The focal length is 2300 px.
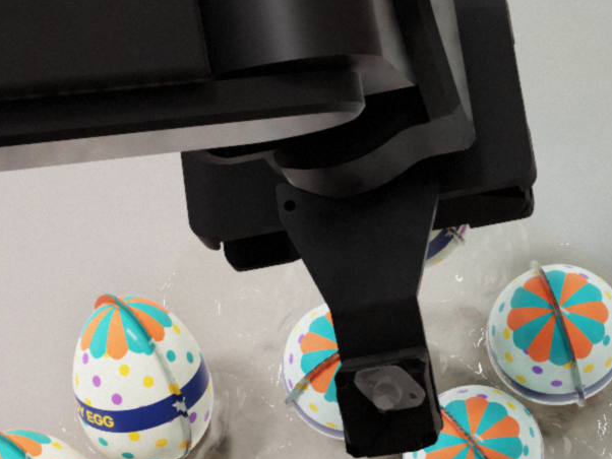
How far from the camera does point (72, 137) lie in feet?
1.617

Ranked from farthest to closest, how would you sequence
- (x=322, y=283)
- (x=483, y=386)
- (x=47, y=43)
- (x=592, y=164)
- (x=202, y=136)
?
(x=592, y=164)
(x=483, y=386)
(x=322, y=283)
(x=202, y=136)
(x=47, y=43)

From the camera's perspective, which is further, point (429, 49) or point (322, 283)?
point (322, 283)

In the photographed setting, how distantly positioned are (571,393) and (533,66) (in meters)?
0.141

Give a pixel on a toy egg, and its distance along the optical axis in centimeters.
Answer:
(145, 379), 79.8 centimeters

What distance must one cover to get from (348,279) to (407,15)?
10.3 centimetres

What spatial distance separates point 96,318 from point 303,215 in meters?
0.161

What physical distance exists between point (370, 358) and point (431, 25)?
109mm

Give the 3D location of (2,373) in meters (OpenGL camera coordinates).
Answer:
(-0.116, -0.055, -0.877)

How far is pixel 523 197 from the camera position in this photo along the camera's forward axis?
0.674m

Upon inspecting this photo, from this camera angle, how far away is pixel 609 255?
84.3cm

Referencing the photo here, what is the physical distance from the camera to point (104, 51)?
490 millimetres

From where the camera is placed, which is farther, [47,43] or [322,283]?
[322,283]

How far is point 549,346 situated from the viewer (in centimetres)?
77.2

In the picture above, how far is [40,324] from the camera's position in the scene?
34.62 inches

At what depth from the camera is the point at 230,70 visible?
20.25 inches

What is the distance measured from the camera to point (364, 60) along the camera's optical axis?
535 mm

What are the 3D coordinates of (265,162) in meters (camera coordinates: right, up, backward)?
(-0.012, 0.020, -0.675)
